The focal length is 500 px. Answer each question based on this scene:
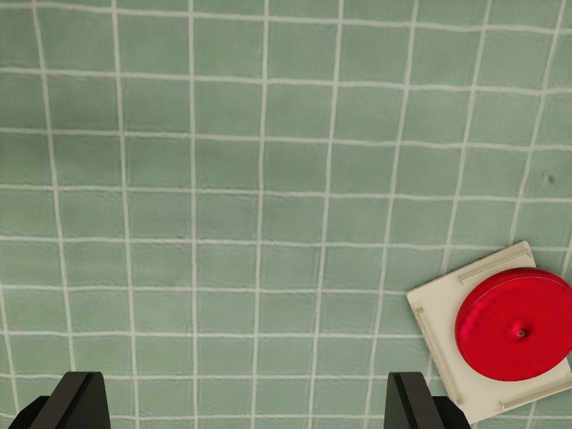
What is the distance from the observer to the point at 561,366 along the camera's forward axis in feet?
1.359

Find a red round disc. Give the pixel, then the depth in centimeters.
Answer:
(492,316), 38.2 centimeters

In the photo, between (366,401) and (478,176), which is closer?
(478,176)

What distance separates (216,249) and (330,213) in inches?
3.47

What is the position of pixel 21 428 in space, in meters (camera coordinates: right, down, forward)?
(-0.053, 0.043, 0.101)

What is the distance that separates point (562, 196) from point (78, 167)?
1.144 ft

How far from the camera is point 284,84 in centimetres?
33.7

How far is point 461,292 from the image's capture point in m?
0.389

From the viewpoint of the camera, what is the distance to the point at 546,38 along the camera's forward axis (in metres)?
0.333

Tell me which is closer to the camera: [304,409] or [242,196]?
[242,196]

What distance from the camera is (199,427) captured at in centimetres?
42.3

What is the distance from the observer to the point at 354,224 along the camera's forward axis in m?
0.372

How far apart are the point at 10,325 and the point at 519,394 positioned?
413 millimetres

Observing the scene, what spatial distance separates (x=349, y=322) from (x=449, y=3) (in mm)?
239

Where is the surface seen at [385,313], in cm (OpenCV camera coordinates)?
(7.8, 7.7, 39.5)

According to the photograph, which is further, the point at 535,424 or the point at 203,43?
the point at 535,424

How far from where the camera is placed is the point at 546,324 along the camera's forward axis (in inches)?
15.21

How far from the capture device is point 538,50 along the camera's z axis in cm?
33.5
